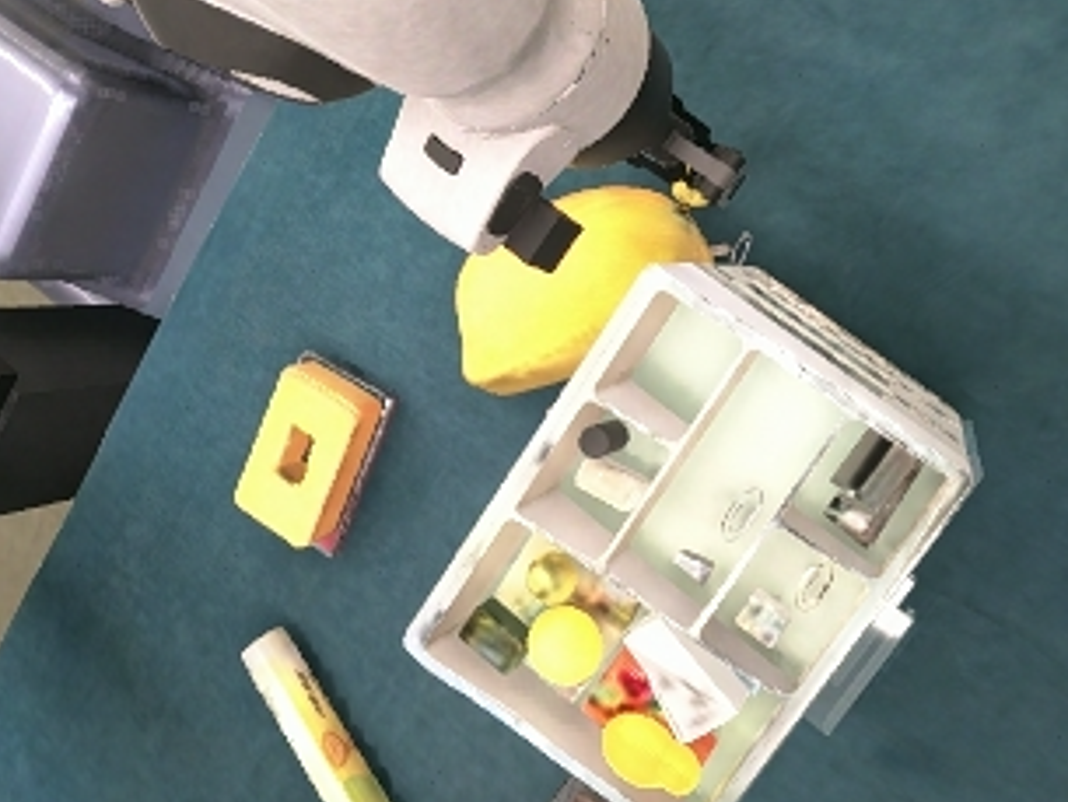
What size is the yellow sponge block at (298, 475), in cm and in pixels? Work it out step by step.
Actual span ≈ 11.9 cm
Endpoints: (276, 532), (339, 375)
Span in the image = √((339 − 276)² + (532 − 375)²) = 169 px
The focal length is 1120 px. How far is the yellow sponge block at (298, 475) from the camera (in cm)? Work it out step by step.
Distance = focal length × actual span / span in the image = 1120 × 11.9 / 169 = 78.9 cm
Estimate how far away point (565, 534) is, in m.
0.504
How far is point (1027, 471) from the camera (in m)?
0.624
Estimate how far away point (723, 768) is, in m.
0.511
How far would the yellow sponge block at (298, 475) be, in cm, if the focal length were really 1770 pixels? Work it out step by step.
Distance = focal length × actual span / span in the image = 1770 × 11.9 / 169 = 124.6 cm
